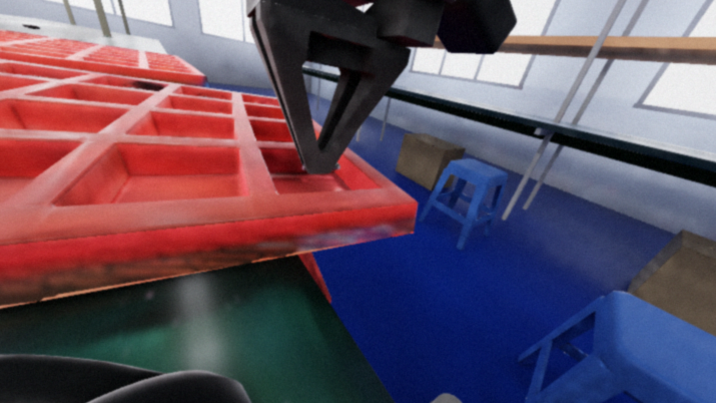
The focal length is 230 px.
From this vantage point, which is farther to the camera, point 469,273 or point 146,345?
point 469,273

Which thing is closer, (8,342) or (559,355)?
(8,342)

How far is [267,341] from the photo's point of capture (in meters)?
0.074

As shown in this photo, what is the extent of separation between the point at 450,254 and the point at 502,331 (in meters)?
0.461

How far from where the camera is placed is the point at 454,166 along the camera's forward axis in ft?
4.525

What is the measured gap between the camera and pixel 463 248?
1395 millimetres

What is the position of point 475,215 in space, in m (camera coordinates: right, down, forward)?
(0.667, 0.077, 1.311)

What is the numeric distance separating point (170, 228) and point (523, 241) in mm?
1963

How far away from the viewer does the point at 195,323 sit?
7.6cm

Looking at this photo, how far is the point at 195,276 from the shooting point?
0.091 metres

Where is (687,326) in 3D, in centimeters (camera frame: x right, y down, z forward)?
(74.8, 28.3, 51.4)

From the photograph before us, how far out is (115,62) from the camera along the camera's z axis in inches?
16.82

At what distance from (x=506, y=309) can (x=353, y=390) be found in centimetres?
128.1

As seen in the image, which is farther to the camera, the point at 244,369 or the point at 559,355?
the point at 559,355

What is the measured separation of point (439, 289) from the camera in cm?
110.3

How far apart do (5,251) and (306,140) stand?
10.2cm

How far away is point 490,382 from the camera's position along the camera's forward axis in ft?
2.548
